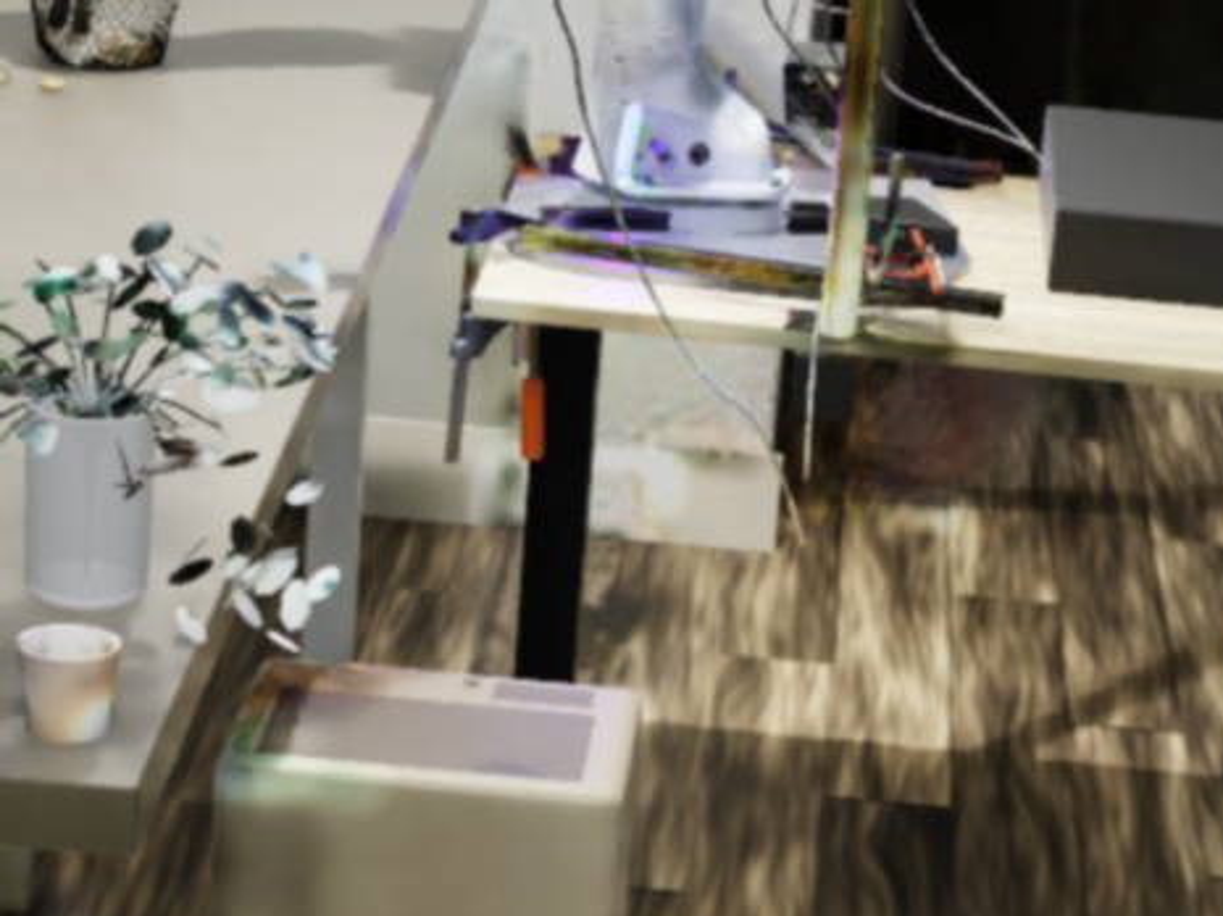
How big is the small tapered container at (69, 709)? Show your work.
Actual size ≈ 5.5 cm
Edges: (21, 683), (115, 683)
Size in pixels = 115 - 21 = 94 px
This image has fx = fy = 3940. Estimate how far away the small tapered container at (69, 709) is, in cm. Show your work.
Depth = focal length * actual size / size in pixels = 3940 * 5.5 / 94 = 230.5 cm
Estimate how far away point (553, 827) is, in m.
3.168
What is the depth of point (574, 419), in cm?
413.7
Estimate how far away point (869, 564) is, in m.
5.565
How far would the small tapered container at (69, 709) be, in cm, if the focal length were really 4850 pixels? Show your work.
Depth = focal length * actual size / size in pixels = 4850 * 5.5 / 94 = 283.8 cm
